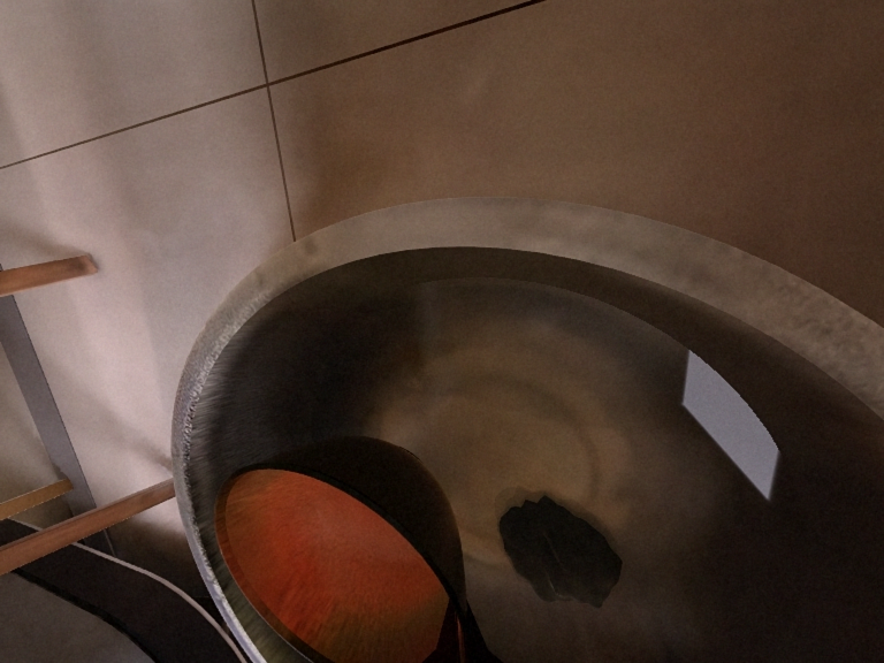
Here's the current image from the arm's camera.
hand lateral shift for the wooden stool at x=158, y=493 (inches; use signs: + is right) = -13.0
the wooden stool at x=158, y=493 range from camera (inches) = 14.1
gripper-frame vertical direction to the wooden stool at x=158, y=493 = down
